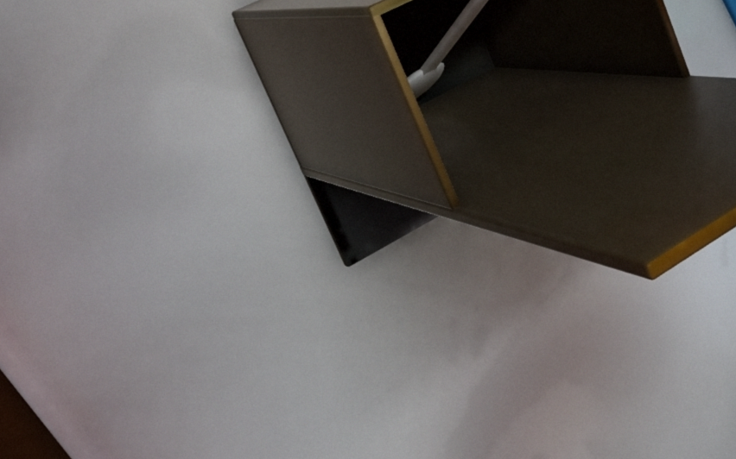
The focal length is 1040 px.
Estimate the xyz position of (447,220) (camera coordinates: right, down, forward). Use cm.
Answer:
(2.7, -0.3, 35.7)

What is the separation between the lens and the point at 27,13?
0.30m

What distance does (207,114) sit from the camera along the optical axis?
1.052ft

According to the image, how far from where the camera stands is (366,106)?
268 millimetres

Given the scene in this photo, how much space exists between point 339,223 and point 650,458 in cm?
15.9

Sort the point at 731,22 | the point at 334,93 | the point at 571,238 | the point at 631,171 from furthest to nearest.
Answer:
1. the point at 731,22
2. the point at 334,93
3. the point at 631,171
4. the point at 571,238

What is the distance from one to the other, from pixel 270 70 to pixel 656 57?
11.3 centimetres

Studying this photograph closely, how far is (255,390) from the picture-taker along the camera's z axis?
331 mm

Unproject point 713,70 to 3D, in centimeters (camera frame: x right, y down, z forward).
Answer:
(13.4, -6.2, 40.3)

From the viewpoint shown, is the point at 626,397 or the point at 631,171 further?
the point at 626,397

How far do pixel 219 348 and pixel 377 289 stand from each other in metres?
0.06

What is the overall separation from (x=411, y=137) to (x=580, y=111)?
5.8 centimetres

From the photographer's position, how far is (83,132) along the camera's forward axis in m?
0.30

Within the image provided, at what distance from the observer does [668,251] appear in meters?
0.20

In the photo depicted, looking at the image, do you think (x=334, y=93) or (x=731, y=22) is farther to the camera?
(x=731, y=22)

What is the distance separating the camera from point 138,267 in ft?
1.03

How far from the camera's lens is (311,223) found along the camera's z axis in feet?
1.10
